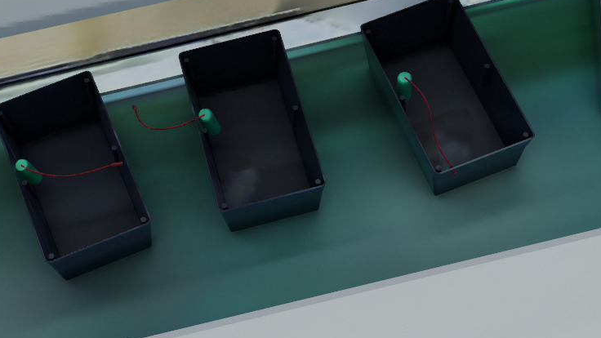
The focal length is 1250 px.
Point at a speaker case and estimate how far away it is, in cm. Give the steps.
Location: (449, 146)
Edges: (404, 8), (489, 175)
Span in pixels = √((489 - 404)² + (175 - 8)²) = 187 px
Physical span ≈ 27.7 cm
Depth = focal length · physical span / span in pixels = 1250 · 27.7 / 187 = 185.2 cm
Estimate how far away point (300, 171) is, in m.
1.82
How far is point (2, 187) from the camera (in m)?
1.84
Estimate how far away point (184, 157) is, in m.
1.85
